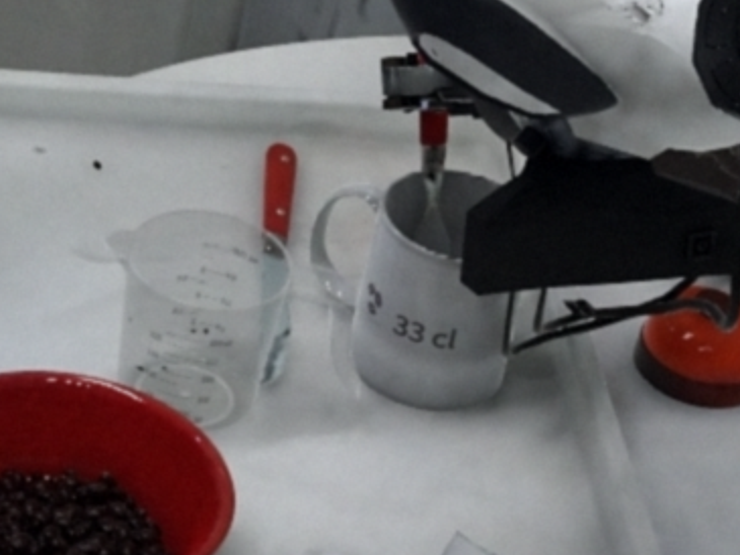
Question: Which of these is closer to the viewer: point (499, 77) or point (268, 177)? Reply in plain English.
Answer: The closer one is point (499, 77).

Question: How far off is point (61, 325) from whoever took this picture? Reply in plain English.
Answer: Its depth is about 1.82 meters.

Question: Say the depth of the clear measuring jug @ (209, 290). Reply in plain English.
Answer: Close to 1.80 meters.

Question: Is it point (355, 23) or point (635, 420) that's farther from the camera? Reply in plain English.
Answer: Looks like point (355, 23).

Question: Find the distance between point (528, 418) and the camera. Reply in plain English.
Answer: Approximately 1.82 meters.

